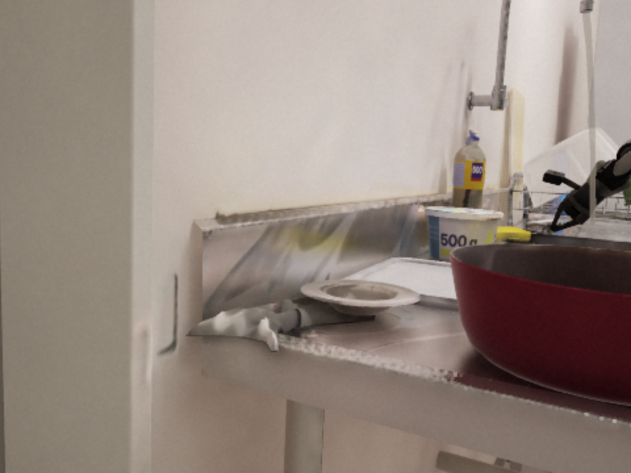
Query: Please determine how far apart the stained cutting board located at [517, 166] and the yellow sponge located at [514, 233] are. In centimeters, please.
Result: 49.1
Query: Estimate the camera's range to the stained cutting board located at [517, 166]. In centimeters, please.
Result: 168.8
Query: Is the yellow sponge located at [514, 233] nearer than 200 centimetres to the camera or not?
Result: Yes.
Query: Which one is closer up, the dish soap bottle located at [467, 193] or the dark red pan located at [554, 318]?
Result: dark red pan
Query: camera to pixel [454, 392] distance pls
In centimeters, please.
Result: 40.3
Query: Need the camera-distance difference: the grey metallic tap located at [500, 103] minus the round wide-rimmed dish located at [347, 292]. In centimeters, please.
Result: 57.7
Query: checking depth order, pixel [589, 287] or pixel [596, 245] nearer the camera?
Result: pixel [589, 287]
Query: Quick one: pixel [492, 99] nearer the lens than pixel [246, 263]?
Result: No.
